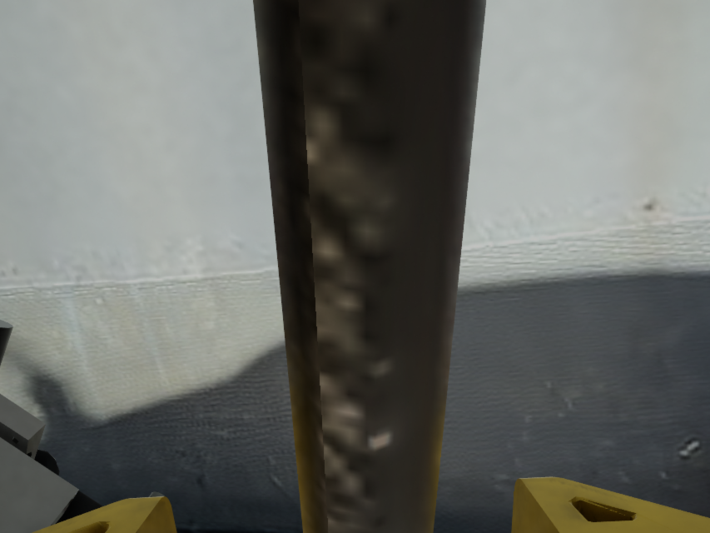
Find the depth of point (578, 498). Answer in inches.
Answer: 3.3 inches
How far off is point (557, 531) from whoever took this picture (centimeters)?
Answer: 7.7 centimeters
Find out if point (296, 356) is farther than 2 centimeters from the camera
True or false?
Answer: True
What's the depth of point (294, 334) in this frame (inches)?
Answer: 2.0 inches
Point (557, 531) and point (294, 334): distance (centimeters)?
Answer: 4.3 centimeters
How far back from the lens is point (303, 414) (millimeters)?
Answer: 55 millimeters
